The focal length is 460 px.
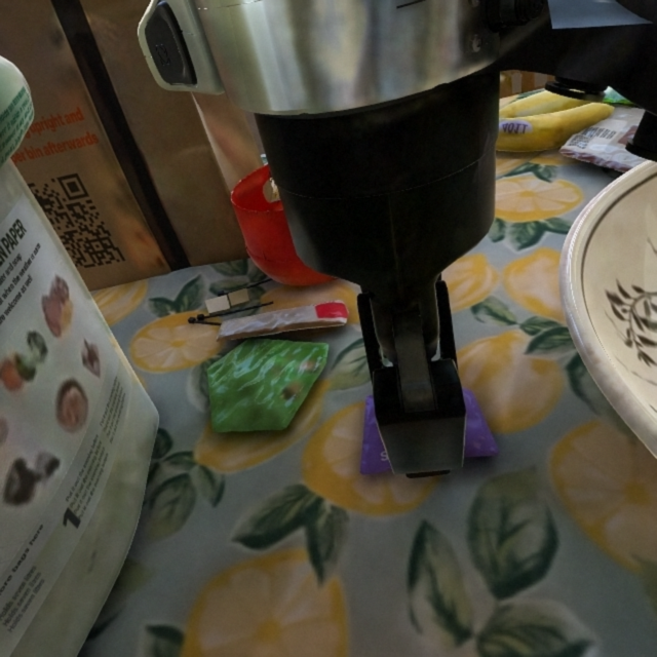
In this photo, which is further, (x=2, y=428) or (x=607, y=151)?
(x=607, y=151)

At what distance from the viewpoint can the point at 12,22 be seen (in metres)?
0.335

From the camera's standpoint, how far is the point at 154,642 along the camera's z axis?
20.2cm

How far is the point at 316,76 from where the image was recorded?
10.4 cm

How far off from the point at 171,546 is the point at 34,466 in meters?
0.091

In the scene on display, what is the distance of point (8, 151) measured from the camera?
17.1 centimetres

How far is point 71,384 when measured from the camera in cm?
19.9

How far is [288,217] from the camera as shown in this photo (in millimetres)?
158

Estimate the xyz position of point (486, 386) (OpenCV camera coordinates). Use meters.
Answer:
(0.091, 0.033, 0.266)

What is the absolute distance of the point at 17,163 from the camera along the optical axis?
15.45 inches

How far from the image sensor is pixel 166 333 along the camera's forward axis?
0.380 m

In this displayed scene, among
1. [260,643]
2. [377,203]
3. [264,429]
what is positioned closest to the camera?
[377,203]

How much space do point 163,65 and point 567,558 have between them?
9.68 inches

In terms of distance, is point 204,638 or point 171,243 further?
point 171,243

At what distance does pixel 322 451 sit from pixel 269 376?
0.215 ft

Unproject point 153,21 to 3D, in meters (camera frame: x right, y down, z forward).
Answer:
(-0.057, -0.100, 0.150)
